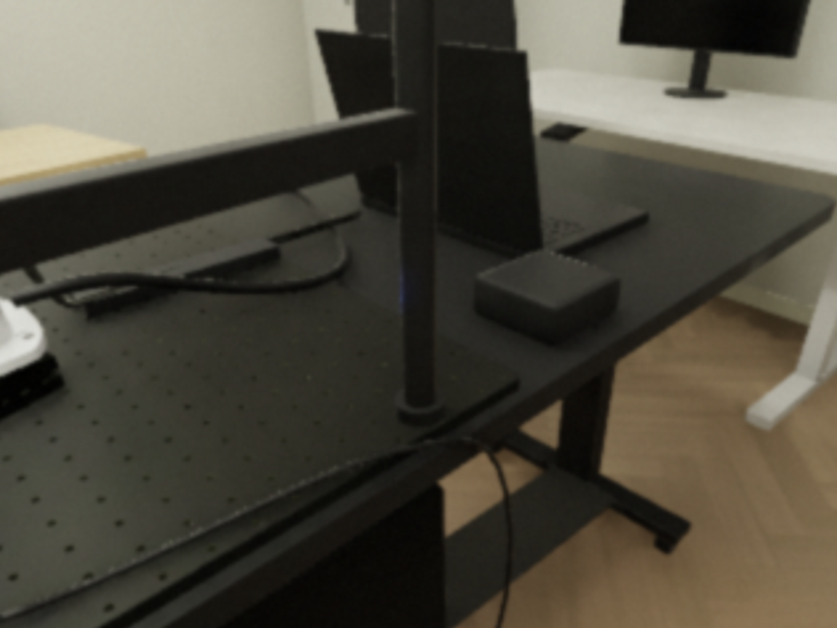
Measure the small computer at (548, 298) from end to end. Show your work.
True size ≈ 13.4 cm
Endpoints: (479, 273), (603, 318)
Size in pixels = √((603 - 479)² + (318 - 273)²) = 132 px
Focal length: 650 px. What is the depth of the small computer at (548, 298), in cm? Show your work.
Distance = focal length · true size / size in pixels = 650 · 13.4 / 132 = 66.0 cm
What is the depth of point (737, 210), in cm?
99.0
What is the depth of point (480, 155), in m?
0.748
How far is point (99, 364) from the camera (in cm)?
57.0
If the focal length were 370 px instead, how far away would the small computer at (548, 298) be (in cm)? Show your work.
Distance = focal length · true size / size in pixels = 370 · 13.4 / 132 = 37.6 cm
